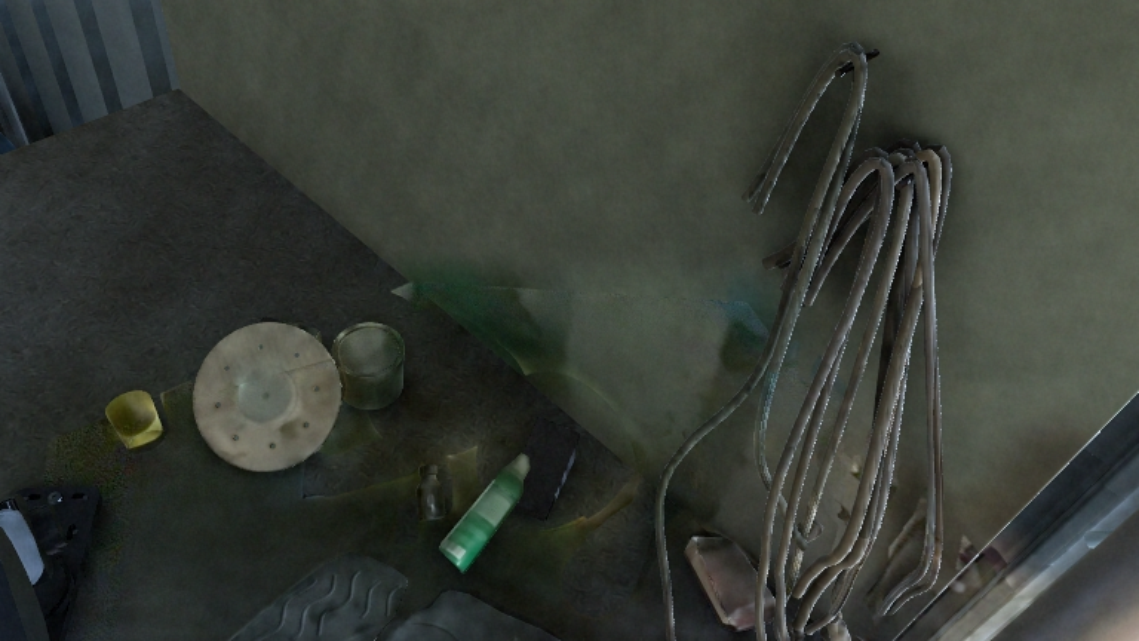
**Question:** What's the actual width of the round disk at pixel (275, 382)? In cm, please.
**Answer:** 14.1

